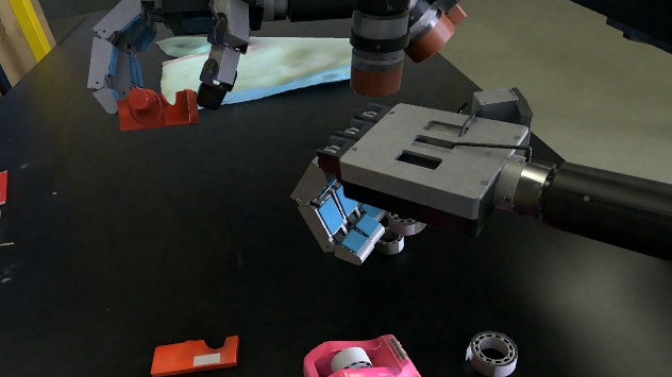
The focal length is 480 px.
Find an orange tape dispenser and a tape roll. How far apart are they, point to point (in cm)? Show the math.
Orange tape dispenser: pixel (153, 107), depth ≈ 53.3 cm
Tape roll: pixel (485, 342), depth ≈ 46.4 cm
Gap in the image plane ≈ 41.3 cm
Depth gap = 53.3 - 46.4 = 6.9 cm
Straight-line distance = √(gap in the image plane² + depth gap²) = √(41.3² + 6.9²) = 41.9 cm
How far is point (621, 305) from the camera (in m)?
0.486
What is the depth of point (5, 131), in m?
1.171
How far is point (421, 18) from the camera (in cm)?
80.5
